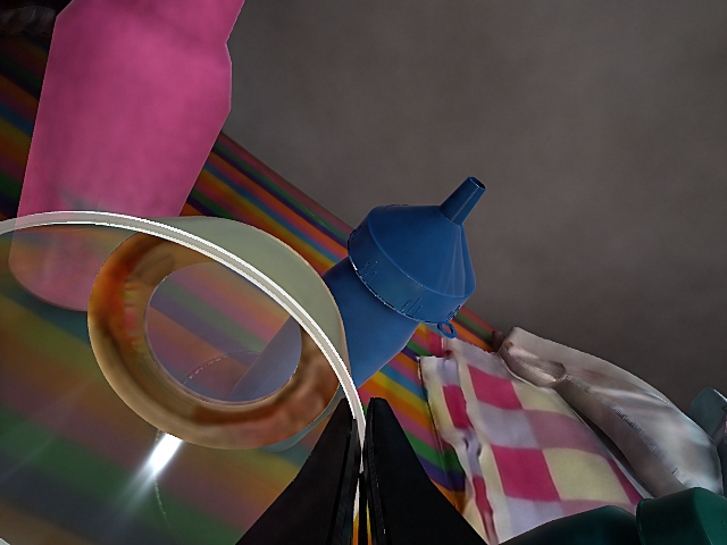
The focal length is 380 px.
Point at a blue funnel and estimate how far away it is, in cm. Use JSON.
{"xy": [411, 271], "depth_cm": 20.4}
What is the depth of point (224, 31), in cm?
21.5
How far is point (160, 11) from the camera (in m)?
0.192
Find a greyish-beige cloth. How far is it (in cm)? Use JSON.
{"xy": [684, 454], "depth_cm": 43.8}
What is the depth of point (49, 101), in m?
0.209
